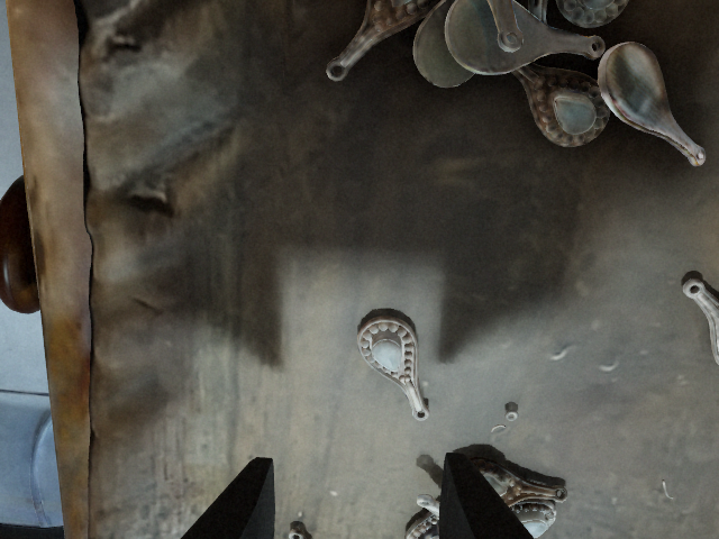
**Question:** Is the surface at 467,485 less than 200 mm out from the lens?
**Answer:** Yes

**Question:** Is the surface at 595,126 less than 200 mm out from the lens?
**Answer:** Yes

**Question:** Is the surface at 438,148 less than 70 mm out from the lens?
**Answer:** No

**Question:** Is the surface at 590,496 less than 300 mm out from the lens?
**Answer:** Yes

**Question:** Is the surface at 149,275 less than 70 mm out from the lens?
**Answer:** No

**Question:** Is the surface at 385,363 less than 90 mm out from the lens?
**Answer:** No

